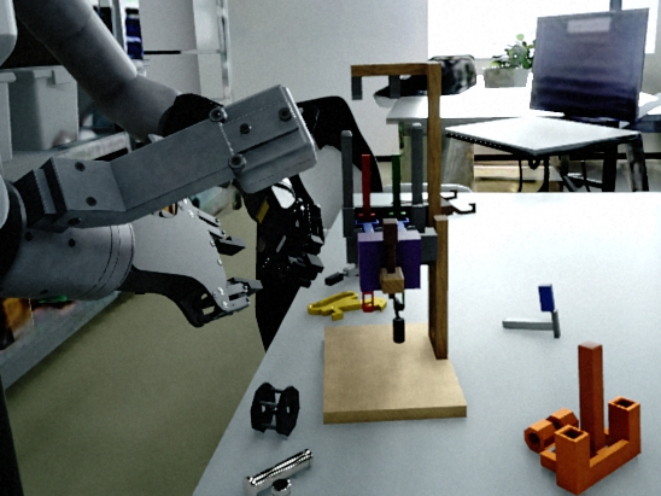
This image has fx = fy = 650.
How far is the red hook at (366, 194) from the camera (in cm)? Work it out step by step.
Physical span: about 6.6 cm
Endpoints: (366, 154), (366, 222)
Span in pixels = 222 - 154 = 68 px
Distance from the camera = focal length * physical span / span in pixels = 650 * 6.6 / 68 = 63.1 cm
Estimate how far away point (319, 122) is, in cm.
182.2
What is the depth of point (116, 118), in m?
0.988
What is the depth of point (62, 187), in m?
0.299
